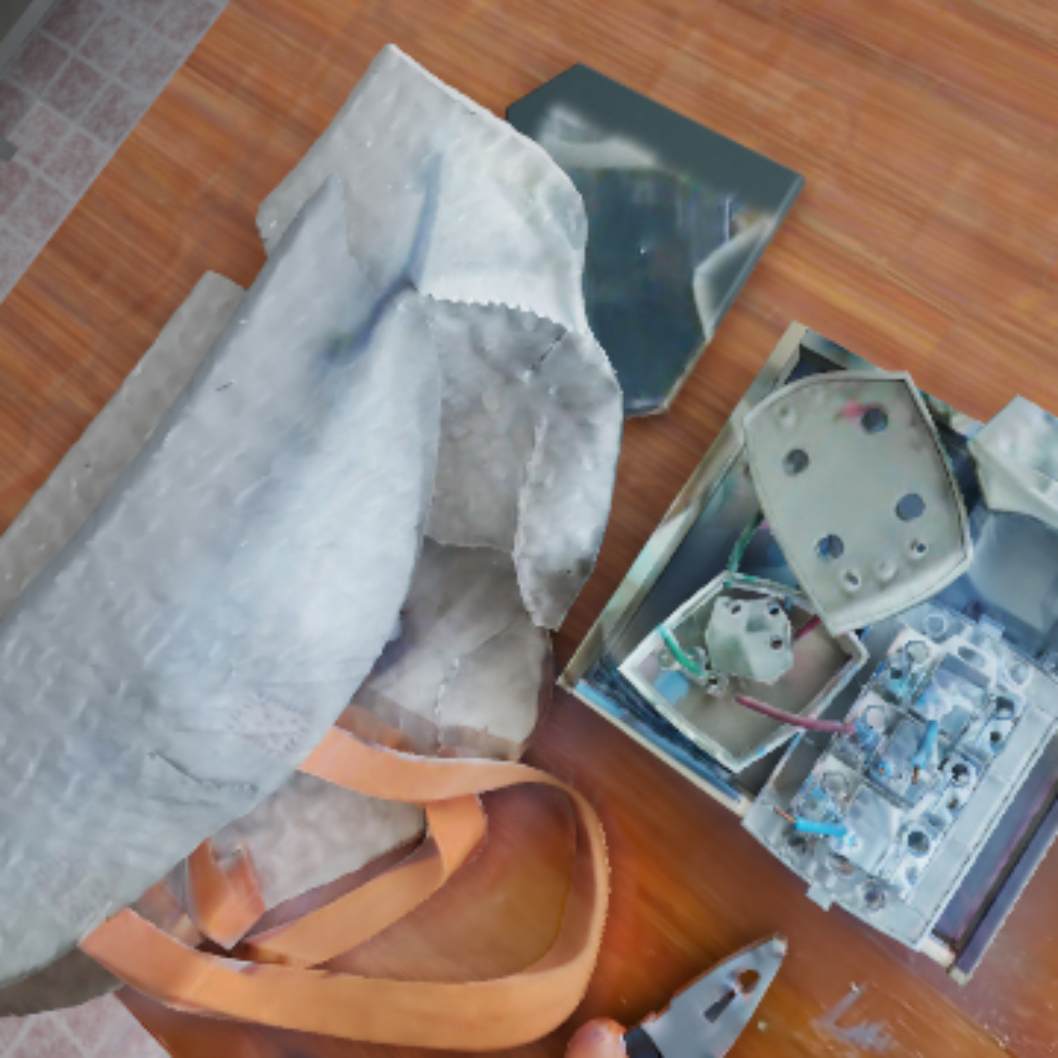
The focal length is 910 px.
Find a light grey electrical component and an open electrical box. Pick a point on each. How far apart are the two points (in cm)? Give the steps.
Light grey electrical component: at (971, 750), depth ≈ 28.7 cm
Open electrical box: at (712, 648), depth ≈ 31.0 cm
Offset across the image ≈ 8.5 cm
Depth offset = 31.0 - 28.7 = 2.3 cm
Straight-line distance = √(offset across the image² + depth offset²) = √(8.5² + 2.3²) = 8.8 cm
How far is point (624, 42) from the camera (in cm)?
44.8
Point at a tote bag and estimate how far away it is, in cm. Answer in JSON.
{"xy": [345, 486], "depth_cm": 33.4}
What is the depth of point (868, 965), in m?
0.349
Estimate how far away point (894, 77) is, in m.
0.417
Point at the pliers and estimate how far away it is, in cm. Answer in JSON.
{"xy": [718, 1012], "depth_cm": 33.7}
